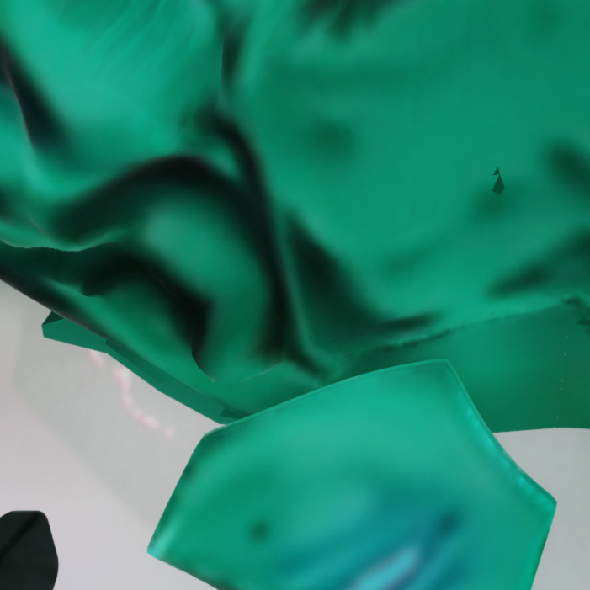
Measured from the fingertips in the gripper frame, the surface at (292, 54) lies 0.010 metres left, 0.054 metres up and 0.046 metres forward.
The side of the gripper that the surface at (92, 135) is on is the left.
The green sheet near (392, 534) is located 0.023 metres from the end effector's fingertips.
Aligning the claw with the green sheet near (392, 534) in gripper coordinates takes 0.005 metres right and 0.014 metres down.
